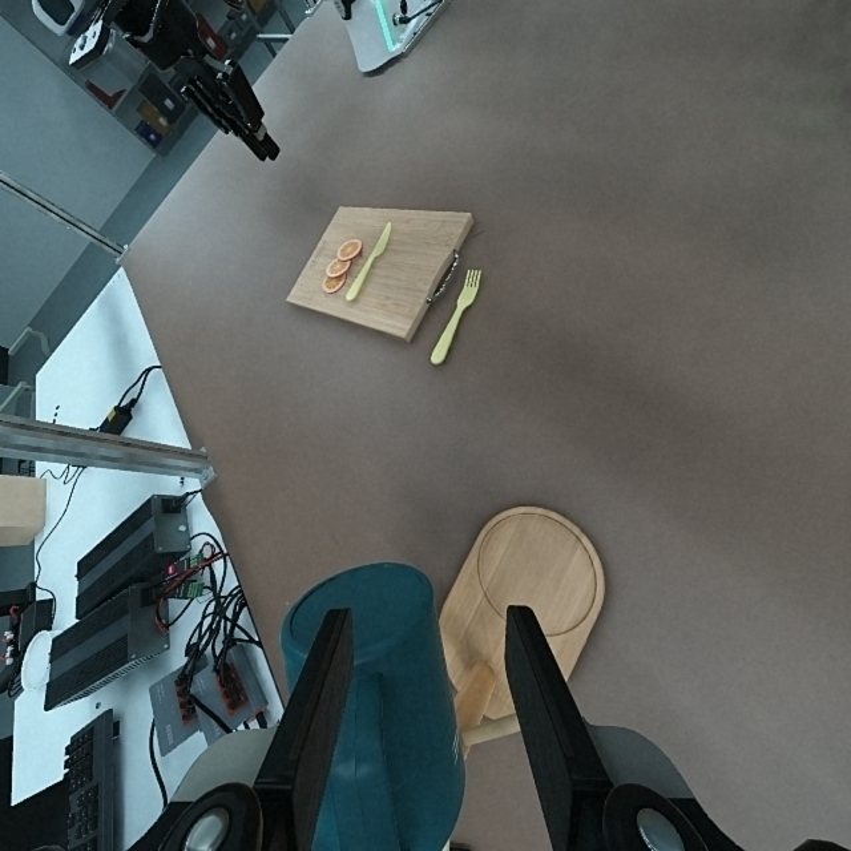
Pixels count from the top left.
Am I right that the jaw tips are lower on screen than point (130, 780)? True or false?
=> False.
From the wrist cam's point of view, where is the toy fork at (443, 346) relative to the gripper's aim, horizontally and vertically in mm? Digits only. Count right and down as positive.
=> [+26, -113]
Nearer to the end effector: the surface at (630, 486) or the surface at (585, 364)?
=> surface at (630, 486)
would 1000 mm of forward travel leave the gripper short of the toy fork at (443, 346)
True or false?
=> False.
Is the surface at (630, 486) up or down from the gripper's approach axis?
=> down
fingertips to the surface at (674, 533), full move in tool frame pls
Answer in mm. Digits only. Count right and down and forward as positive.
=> [+244, +82, +199]
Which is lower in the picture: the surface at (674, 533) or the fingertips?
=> The fingertips.
